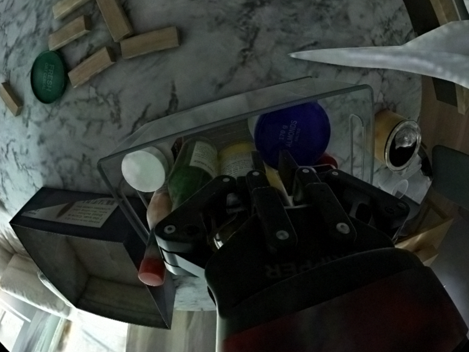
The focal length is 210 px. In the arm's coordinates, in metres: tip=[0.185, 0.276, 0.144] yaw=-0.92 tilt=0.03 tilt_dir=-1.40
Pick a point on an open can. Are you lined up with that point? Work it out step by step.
Open can: at (407, 139)
Spot straight below the gripper: (257, 140)
Error right in the image ≈ 0.248 m
Error up in the image ≈ -0.011 m
Image right, in the arm's axes = (cos(yaw), sin(yaw)) = (cos(-0.92), sin(-0.92)) = (0.606, -0.796)
Image up, in the arm's axes = (-sin(yaw), cos(yaw)) = (0.796, 0.606)
Move = error right × image right + error up × image up = 0.248 × (0.606, -0.796) + (-0.011) × (0.796, 0.606) = (0.142, -0.204) m
Target = tip + move = (0.185, 0.276) + (0.142, -0.204) = (0.327, 0.072) m
Length of the move = √(0.142² + (-0.204)²) = 0.249 m
Lined up (within 0.02 m)? 0.249 ≥ 0.02, so no
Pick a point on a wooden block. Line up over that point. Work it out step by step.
Wooden block: at (81, 29)
Spot straight below the gripper: (257, 140)
Error right in the image ≈ -0.221 m
Error up in the image ≈ 0.158 m
Image right, in the arm's axes = (cos(yaw), sin(yaw)) = (cos(-0.92), sin(-0.92)) = (0.606, -0.796)
Image up, in the arm's axes = (-sin(yaw), cos(yaw)) = (0.796, 0.606)
Move = error right × image right + error up × image up = -0.221 × (0.606, -0.796) + 0.158 × (0.796, 0.606) = (-0.008, 0.272) m
Target = tip + move = (0.185, 0.276) + (-0.008, 0.272) = (0.177, 0.548) m
Length of the move = √((-0.008)² + 0.272²) = 0.272 m
Lined up to begin with (within 0.02 m)? 0.272 ≥ 0.02, so no
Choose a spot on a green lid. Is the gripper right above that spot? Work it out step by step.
Green lid: at (49, 68)
Spot straight below the gripper: (257, 140)
Error right in the image ≈ -0.303 m
Error up in the image ≈ 0.120 m
Image right, in the arm's axes = (cos(yaw), sin(yaw)) = (cos(-0.92), sin(-0.92)) = (0.606, -0.796)
Image up, in the arm's axes = (-sin(yaw), cos(yaw)) = (0.796, 0.606)
Move = error right × image right + error up × image up = -0.303 × (0.606, -0.796) + 0.120 × (0.796, 0.606) = (-0.088, 0.314) m
Target = tip + move = (0.185, 0.276) + (-0.088, 0.314) = (0.097, 0.590) m
Length of the move = √((-0.088)² + 0.314²) = 0.326 m
Lined up (within 0.02 m)? 0.326 ≥ 0.02, so no
